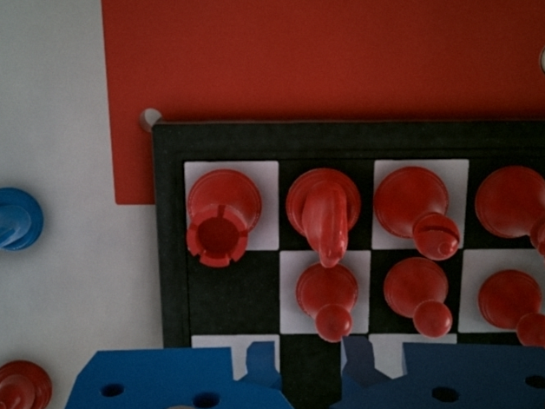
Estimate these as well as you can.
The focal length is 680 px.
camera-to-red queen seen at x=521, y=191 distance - 15 cm
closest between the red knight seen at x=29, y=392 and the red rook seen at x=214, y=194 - the red rook
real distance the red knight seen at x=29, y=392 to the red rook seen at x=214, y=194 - 8 cm
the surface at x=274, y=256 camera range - 16 cm
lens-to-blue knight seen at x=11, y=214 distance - 16 cm
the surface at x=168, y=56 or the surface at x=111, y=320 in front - the surface at x=168, y=56
